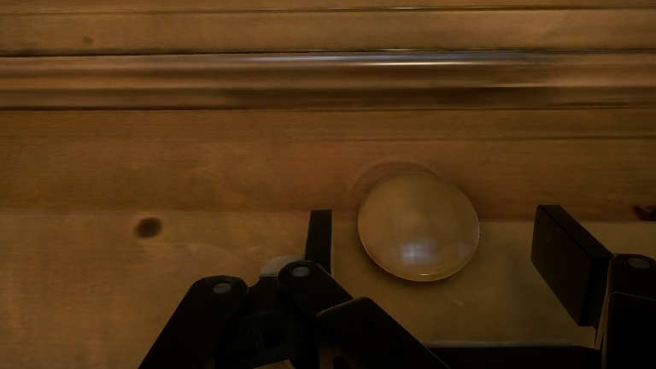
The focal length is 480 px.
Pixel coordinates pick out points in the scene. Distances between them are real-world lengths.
Please determine how far apart point (581, 146) and point (412, 268) are. A rough figure will do.

11 cm

Please determine how far apart point (96, 280) and point (175, 325) are. A rough figure will do.

11 cm

Please determine how far apart point (224, 342) and point (34, 368) are. A rough figure will do.

11 cm

What's the distance from my viewpoint to point (34, 368)? A rough figure will do.

17 cm

Is it point (224, 342) or point (581, 146) that's closer to the camera?

Point (224, 342)

